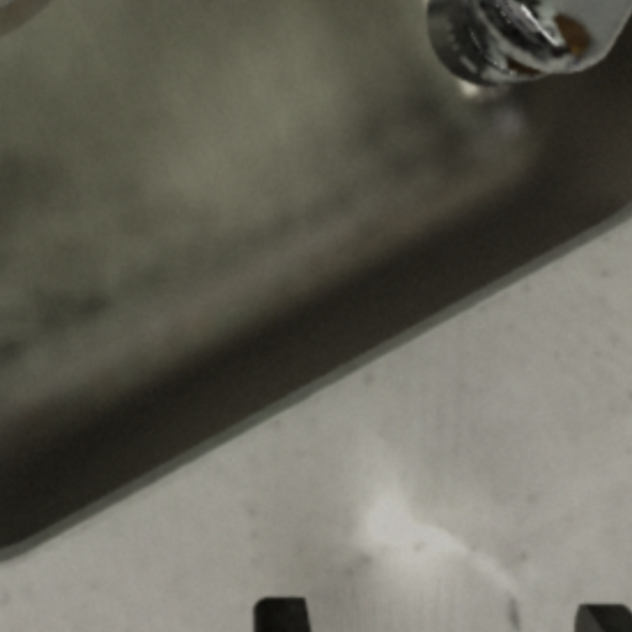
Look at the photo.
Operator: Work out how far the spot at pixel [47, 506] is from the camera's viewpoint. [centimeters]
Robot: 37.8
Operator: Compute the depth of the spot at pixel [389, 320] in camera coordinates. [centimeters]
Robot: 39.3
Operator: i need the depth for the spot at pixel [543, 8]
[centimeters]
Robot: 18.0
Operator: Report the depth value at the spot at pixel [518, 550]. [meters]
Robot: 0.353
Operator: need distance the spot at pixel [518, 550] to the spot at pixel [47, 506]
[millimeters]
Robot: 141
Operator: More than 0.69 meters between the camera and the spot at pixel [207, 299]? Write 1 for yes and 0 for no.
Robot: 0
